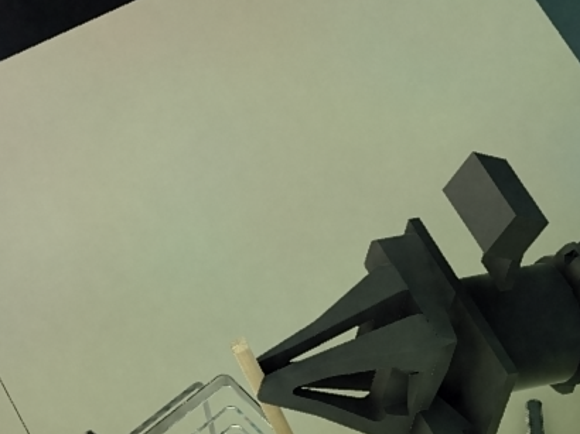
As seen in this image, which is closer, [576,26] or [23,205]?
[23,205]

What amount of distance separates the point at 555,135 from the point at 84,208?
28.1 centimetres

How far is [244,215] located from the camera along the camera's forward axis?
6.650 feet

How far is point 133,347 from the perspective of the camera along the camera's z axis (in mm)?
1985

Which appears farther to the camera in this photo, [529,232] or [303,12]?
[303,12]

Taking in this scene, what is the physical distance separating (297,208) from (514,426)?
197 millimetres

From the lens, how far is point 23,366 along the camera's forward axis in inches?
78.18

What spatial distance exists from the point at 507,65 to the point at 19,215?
12.00 inches

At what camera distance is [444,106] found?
205.4 cm

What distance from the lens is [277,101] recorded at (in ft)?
6.79

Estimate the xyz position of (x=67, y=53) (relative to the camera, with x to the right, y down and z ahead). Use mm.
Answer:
(-136, -100, 2106)

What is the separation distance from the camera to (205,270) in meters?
2.01

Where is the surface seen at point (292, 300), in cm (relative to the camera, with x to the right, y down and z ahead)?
(0.1, 4.8, 199.1)

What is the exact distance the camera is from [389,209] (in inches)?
79.46

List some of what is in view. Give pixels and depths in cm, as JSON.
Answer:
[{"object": "metal spoon", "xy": [536, 416], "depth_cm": 192.8}]

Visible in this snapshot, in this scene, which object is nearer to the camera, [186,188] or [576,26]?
[186,188]

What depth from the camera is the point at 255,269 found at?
2.00 metres

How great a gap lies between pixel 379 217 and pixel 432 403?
0.44m
